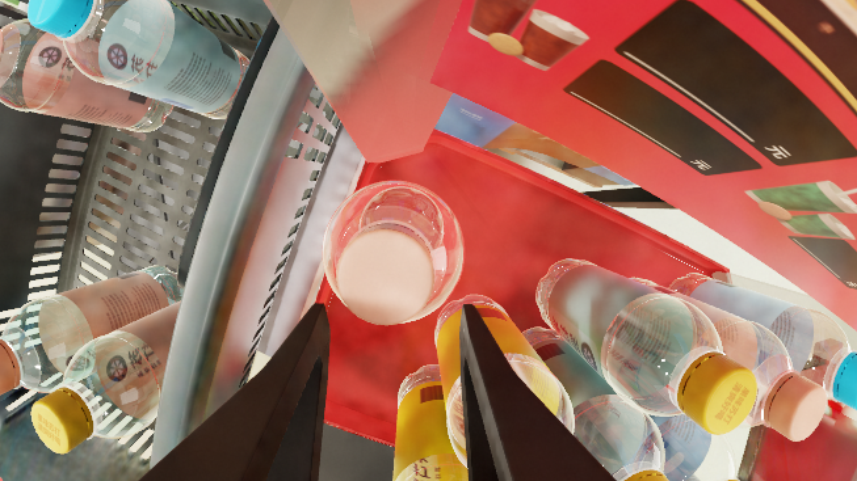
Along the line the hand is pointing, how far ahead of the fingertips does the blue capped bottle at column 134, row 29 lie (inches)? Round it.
5 inches
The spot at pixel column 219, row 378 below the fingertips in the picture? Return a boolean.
true
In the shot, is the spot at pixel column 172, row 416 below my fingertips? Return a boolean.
true
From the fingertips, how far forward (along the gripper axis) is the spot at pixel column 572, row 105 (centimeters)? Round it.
1 centimeter
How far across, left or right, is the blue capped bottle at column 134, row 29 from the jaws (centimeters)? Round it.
left 13 centimeters
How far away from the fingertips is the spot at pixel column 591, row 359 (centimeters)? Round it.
15 centimeters
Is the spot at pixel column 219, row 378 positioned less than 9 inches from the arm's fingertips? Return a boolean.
true
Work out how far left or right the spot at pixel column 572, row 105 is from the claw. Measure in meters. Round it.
right 0.04 meters
